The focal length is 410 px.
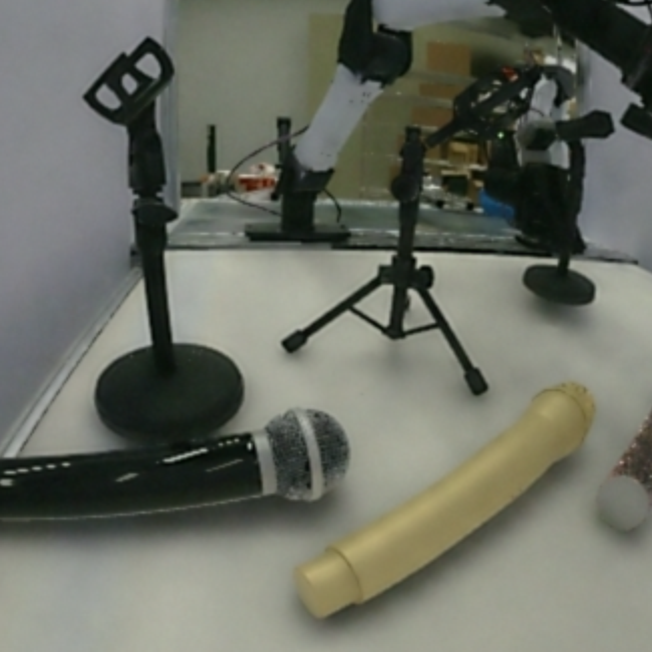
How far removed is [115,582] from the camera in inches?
5.77

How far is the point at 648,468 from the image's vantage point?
18.1 centimetres

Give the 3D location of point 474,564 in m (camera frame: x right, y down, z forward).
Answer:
(0.080, 0.123, 0.177)

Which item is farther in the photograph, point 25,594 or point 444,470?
point 444,470

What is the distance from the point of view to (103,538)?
0.550 ft

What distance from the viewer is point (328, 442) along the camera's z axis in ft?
0.648

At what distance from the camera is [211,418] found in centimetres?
25.3

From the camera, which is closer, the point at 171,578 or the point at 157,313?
the point at 171,578

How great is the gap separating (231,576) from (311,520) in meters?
0.054

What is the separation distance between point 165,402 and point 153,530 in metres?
0.092

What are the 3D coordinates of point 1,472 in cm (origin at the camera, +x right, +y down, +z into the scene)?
(-16.0, 7.9, 14.8)

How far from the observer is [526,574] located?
0.552 ft

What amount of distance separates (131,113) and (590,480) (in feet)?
1.229

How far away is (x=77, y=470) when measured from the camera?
16.2 cm

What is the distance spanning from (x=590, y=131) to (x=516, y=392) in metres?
0.335

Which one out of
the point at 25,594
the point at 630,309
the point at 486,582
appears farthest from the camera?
the point at 630,309

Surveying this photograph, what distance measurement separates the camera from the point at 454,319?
456 mm
